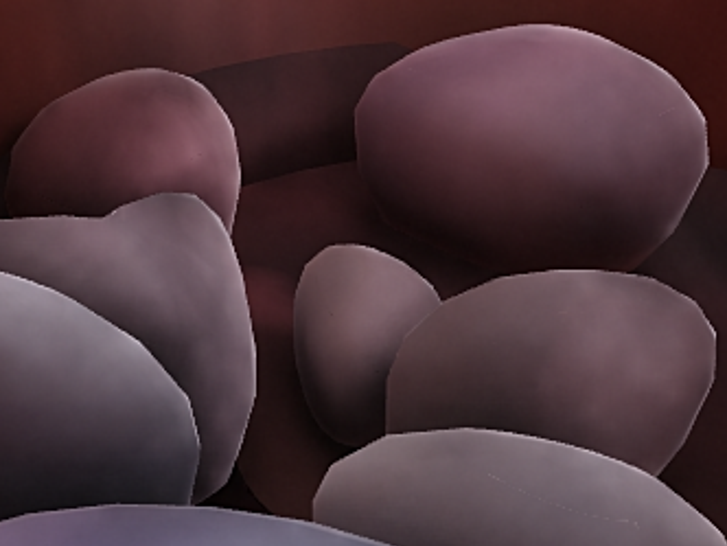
please estimate depth for the pebble at pixel x=485, y=158
(in cm) Digits only.
15.9
Could you estimate how far point x=340, y=387 is from the camera in cm? Digits only.
12.6
Distance, point x=141, y=240 to the pebble at pixel x=485, y=158 in cm? Digits only.
5.9
Less than 6.3 cm between the lens and point x=662, y=424? Write 1 for yes and 0 for no.
0
Looking at this photo, would you say point x=664, y=80 is nearer to the camera than point x=27, y=132? Write 1 for yes and 0 for no.
0
What's farther from the viewpoint: point x=163, y=207 or point x=520, y=189?
point x=520, y=189
